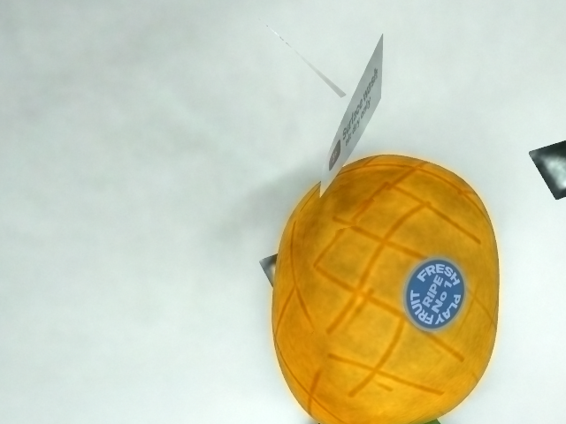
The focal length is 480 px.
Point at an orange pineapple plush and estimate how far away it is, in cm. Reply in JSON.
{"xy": [383, 283], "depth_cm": 13.5}
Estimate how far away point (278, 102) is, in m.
0.220
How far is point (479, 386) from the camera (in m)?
0.218
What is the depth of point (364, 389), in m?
0.142
